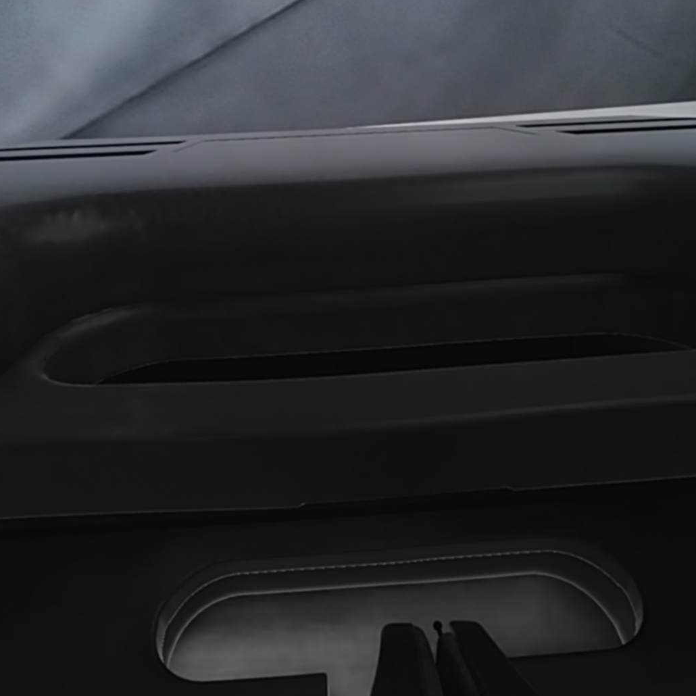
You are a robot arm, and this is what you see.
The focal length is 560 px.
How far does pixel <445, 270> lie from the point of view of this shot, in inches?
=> 3.5
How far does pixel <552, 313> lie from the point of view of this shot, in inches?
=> 3.6
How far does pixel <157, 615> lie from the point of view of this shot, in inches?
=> 4.2
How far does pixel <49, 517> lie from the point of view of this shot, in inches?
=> 4.9
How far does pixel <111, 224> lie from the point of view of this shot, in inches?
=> 3.3
